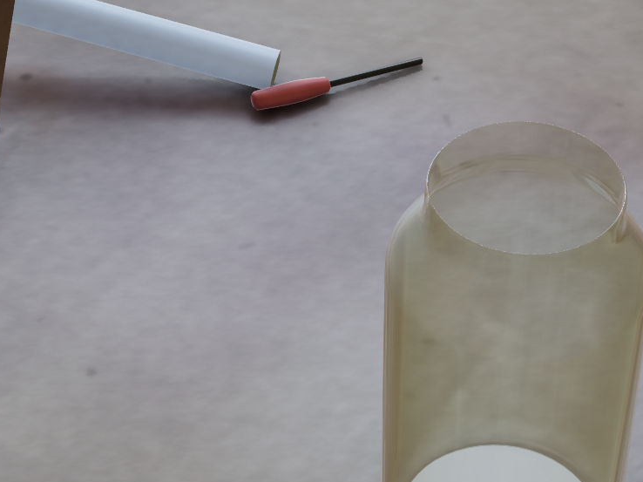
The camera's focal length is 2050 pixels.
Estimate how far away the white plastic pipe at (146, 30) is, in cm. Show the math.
Real size ≈ 2.7 cm
Endpoints: (140, 56), (151, 15)
Size in pixels = sqrt((151 - 140)^2 + (56 - 15)^2) = 42 px
Distance from the camera = focal length * real size / size in pixels = 2050 * 2.7 / 42 = 131.8 cm
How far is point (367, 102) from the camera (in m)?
1.308
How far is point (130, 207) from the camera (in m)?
1.229
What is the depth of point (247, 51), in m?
1.291
